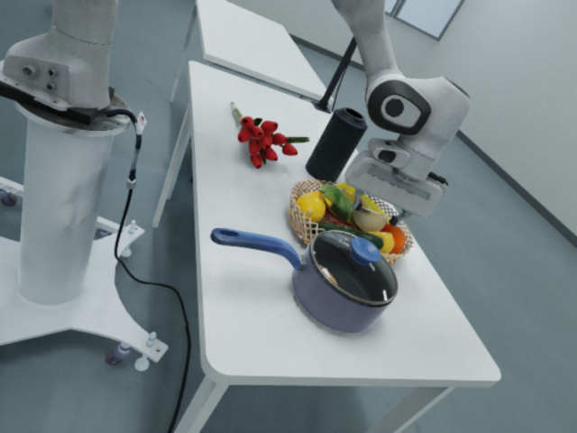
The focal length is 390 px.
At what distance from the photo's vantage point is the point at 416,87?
0.696 meters

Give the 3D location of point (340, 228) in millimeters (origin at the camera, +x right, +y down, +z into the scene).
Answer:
(107, 25, 812)

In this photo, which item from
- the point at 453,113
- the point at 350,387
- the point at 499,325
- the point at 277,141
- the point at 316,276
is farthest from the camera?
the point at 499,325

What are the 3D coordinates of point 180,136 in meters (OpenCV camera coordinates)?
(-0.415, -0.307, 1.513)

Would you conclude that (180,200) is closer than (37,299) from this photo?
No

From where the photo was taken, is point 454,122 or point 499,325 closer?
point 454,122

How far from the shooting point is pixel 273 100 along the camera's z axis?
1443 millimetres

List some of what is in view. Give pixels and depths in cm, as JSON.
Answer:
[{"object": "saucepan", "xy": [331, 308], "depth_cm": 64.2}, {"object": "wicker basket", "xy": [297, 222], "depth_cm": 81.9}, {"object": "red flowers", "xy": [262, 138], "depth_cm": 95.9}, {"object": "white table", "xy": [257, 42], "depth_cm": 200.6}, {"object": "dark ribbed vase", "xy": [344, 134], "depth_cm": 101.3}, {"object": "cookware", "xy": [354, 258], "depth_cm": 67.1}]

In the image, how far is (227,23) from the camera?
2065mm

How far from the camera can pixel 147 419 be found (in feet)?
3.789

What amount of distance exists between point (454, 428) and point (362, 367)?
1.277m

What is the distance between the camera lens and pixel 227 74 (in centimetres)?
145.2

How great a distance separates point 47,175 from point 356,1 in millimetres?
760

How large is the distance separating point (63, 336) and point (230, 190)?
80.9 cm

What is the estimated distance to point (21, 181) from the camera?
1649mm

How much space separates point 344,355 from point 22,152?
1.810 metres

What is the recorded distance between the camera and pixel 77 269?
113.0 centimetres

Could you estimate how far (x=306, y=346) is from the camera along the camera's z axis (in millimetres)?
624
